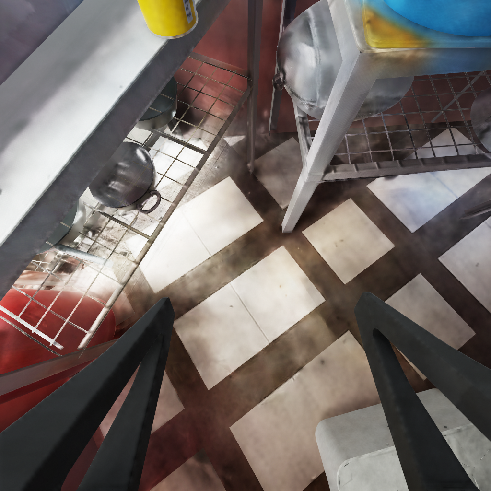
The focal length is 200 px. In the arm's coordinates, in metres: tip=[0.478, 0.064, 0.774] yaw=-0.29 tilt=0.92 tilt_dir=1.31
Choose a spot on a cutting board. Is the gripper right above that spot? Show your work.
Cutting board: at (386, 27)
Spot straight below the gripper: (253, 298)
Offset right in the image ≈ 0.163 m
Offset up in the image ≈ 0.330 m
Image right, in the arm's axes = (cos(yaw), sin(yaw)) = (cos(-0.29), sin(-0.29)) = (0.958, -0.286)
Image up, in the arm's axes = (-sin(yaw), cos(yaw)) = (0.286, 0.958)
Move = offset right · image right + offset up · image up = 0.163 · (0.958, -0.286) + 0.330 · (0.286, 0.958) = (0.251, 0.270) m
Target = tip + move = (0.478, 0.064) + (0.251, 0.270) = (0.729, 0.334) m
Distance to move = √(0.251² + 0.270²) = 0.369 m
Lined up (within 0.02 m)? 0.369 ≥ 0.02, so no
